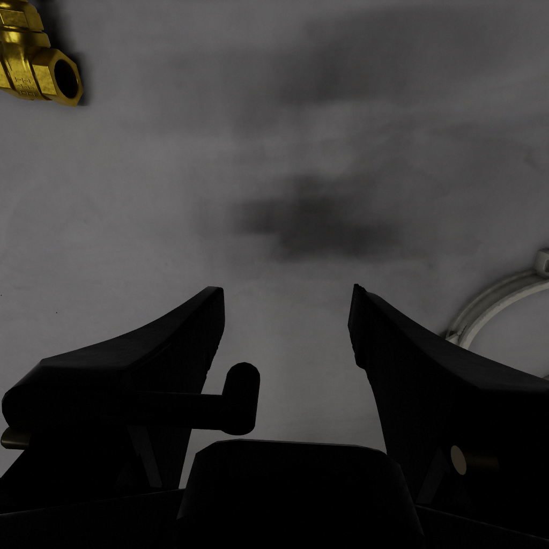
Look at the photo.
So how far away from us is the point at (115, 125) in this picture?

About 17cm.

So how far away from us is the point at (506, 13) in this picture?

About 14cm.

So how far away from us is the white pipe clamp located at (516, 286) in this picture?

About 19cm.

